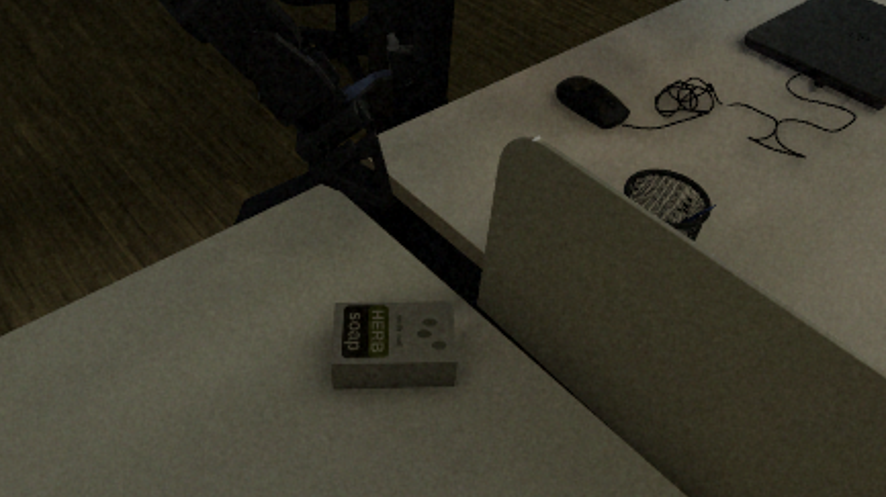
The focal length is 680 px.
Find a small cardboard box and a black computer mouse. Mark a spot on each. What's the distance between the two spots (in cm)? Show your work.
Small cardboard box: pixel (383, 356), depth ~ 62.7 cm
Black computer mouse: pixel (586, 91), depth ~ 94.2 cm
Difference in the image plane ~ 38.6 cm
Depth difference = 94.2 - 62.7 = 31.5 cm
Total distance = sqrt(difference in the image plane**2 + depth difference**2) = sqrt(38.6**2 + 31.5**2) = 49.8 cm
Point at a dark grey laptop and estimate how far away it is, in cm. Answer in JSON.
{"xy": [850, 56], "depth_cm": 110.6}
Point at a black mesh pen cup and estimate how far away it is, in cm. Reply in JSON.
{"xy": [686, 207], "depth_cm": 72.8}
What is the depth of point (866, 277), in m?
0.765
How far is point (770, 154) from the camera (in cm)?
92.4
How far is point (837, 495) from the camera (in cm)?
49.3
